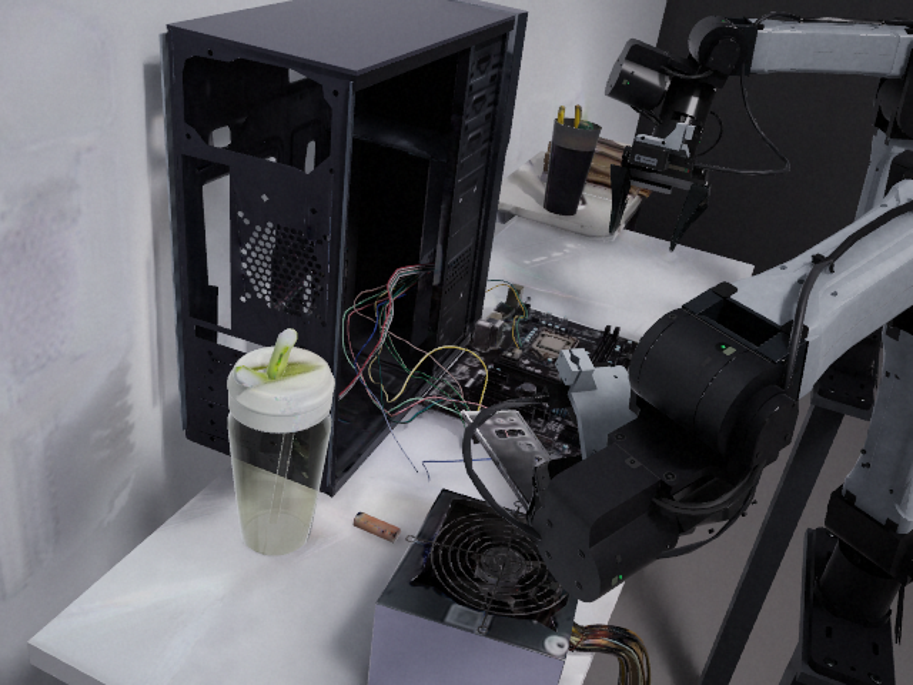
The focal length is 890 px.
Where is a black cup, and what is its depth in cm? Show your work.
Pixel: (568, 183)
Edge pixels: (558, 213), (576, 128)
Apparent size = √((576 - 558)² + (213 - 128)²) = 87 px
True size ≈ 15.7 cm
Distance from the camera = focal length · true size / apparent size = 890 · 15.7 / 87 = 160.6 cm
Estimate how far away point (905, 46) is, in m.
1.017
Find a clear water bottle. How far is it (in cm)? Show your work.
Pixel: (261, 464)
Edge pixels: (234, 483), (320, 484)
Apparent size = √((320 - 234)² + (484 - 483)²) = 86 px
True size ≈ 7.5 cm
Distance from the camera = focal length · true size / apparent size = 890 · 7.5 / 86 = 77.6 cm
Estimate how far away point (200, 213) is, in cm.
83.4
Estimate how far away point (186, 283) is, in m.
0.840
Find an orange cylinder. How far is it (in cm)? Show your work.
Pixel: (373, 523)
Edge pixels: (355, 517), (398, 536)
Apparent size = √((398 - 355)² + (536 - 517)²) = 47 px
True size ≈ 4.6 cm
Distance from the camera = focal length · true size / apparent size = 890 · 4.6 / 47 = 87.1 cm
